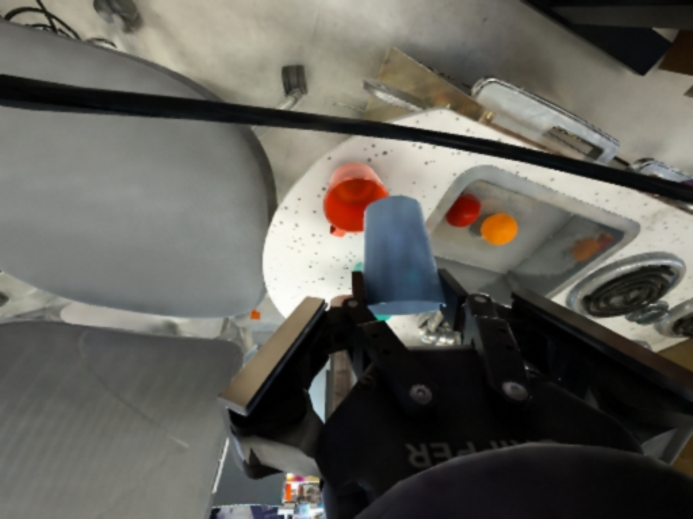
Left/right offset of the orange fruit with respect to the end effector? 0.174m right.
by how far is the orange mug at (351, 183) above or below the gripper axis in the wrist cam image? 0.047m up.
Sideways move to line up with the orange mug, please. 0.027m left.
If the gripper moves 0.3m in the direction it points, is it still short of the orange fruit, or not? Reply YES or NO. NO.
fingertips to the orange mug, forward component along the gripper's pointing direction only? 0.112m.
